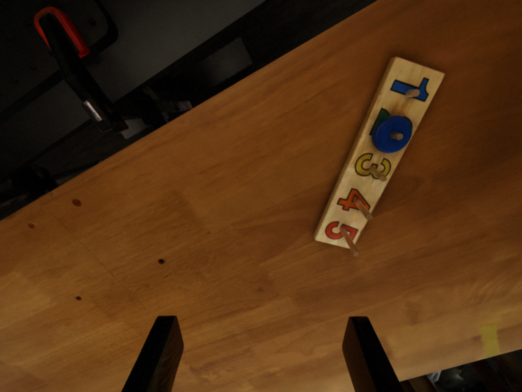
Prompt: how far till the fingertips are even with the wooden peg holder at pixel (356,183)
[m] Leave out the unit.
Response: 0.180

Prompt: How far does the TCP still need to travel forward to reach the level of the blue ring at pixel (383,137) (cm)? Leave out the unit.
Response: 17.1

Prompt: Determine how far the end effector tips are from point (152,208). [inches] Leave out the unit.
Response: 9.5

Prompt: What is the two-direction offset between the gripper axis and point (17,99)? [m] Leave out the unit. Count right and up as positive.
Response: -0.246, 0.078

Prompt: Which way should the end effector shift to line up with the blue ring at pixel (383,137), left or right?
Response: right

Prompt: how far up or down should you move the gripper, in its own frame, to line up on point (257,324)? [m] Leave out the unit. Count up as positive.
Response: -0.266

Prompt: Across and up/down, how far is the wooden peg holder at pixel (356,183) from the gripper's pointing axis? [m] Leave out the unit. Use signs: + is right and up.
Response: 0.112, -0.012

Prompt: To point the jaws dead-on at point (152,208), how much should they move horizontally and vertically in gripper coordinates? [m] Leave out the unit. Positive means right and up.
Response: -0.141, -0.051

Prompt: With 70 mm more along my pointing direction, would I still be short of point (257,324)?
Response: yes

